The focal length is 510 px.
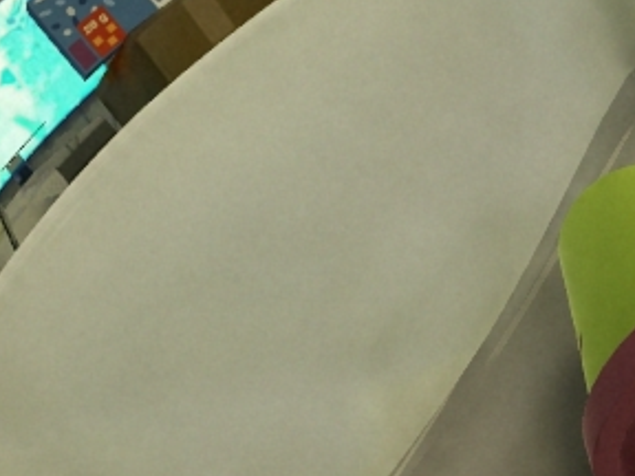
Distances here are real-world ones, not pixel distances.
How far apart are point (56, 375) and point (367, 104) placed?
86 mm

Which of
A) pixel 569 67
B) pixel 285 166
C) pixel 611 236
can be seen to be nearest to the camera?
pixel 611 236

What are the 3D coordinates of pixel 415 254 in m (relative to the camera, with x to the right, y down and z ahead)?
(0.023, 0.004, 0.120)

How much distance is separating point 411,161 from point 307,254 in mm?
35

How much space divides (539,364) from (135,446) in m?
0.093

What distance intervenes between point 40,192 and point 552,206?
1472mm

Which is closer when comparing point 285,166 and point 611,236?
point 611,236

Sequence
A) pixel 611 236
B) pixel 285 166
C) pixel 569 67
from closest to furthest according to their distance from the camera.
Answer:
pixel 611 236 < pixel 285 166 < pixel 569 67

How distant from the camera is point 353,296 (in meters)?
0.113

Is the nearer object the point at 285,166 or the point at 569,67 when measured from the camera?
the point at 285,166

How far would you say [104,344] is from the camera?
3.53 inches

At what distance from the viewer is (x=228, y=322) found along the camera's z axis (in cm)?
10.1

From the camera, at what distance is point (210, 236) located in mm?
100

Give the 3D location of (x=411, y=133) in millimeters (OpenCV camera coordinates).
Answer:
(22, -25, 121)

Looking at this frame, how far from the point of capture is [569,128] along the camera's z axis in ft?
0.484

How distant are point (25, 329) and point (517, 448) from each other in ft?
0.339

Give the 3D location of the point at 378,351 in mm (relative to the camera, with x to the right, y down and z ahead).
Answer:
(14, 26, 114)

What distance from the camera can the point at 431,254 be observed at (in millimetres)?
122

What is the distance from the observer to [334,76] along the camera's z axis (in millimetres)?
112

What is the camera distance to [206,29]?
110.6cm

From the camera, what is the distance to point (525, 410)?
0.105 metres

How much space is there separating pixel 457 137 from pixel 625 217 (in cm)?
5.9
